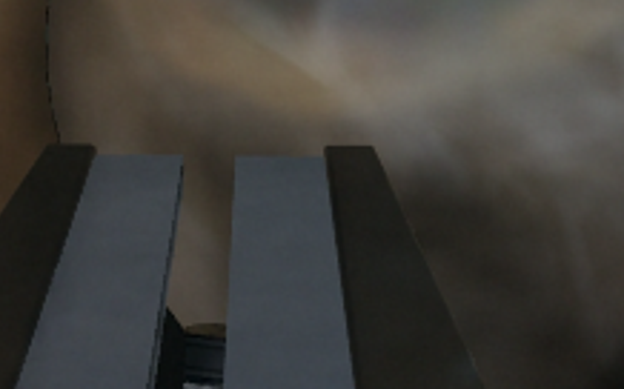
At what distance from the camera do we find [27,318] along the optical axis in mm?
90

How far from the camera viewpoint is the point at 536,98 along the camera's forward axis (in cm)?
13.8

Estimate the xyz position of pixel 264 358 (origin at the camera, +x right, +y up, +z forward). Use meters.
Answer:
(-0.003, -0.010, 0.087)

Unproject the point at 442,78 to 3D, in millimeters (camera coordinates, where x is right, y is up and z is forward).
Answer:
(13, 11, 141)

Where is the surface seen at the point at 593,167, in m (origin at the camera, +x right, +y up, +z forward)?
(0.026, 0.003, 0.138)

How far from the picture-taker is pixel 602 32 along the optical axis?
135mm

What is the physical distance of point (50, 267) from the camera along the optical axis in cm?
9.8

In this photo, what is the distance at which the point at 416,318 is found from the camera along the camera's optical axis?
0.299ft

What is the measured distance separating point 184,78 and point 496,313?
40 mm

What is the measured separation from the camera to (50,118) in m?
0.161

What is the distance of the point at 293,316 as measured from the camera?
0.093 m

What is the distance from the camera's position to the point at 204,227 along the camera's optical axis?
0.159m

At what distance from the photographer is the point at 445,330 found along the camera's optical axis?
3.53 inches
